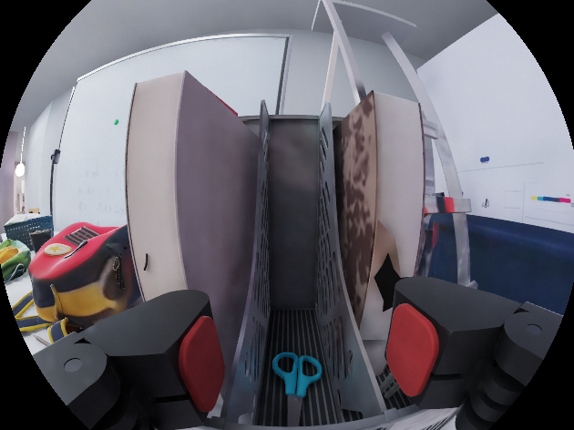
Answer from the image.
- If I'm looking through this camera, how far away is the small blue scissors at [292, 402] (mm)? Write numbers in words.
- one hundred twenty-six millimetres
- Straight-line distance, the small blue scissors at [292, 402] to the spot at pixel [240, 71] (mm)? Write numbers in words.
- one thousand one hundred twenty-seven millimetres
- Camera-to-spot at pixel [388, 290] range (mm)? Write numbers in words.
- one hundred thirty-five millimetres
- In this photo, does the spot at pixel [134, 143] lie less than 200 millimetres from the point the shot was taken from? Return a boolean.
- true
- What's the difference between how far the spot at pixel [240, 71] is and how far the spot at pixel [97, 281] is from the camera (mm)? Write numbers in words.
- six hundred seven millimetres
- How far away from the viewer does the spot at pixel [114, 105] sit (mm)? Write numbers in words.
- seven hundred nineteen millimetres
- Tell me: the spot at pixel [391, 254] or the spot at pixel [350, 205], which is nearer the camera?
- the spot at pixel [391, 254]
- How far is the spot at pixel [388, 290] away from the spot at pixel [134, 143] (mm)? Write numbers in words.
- two hundred three millimetres
